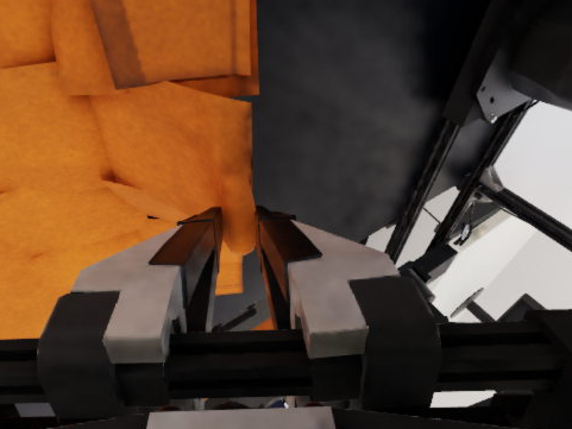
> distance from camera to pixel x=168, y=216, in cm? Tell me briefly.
26.9 centimetres from the camera.
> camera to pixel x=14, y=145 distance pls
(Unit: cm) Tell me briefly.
Roughly 18.0 centimetres from the viewpoint.
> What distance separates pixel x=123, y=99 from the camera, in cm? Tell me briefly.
About 16.4 centimetres.
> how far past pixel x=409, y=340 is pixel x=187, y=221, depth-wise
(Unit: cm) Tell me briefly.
The gap is 5.6 centimetres.
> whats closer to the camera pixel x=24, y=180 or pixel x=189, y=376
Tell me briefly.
pixel x=189, y=376
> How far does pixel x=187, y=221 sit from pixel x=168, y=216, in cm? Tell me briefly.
Straight line: 14.0 centimetres.
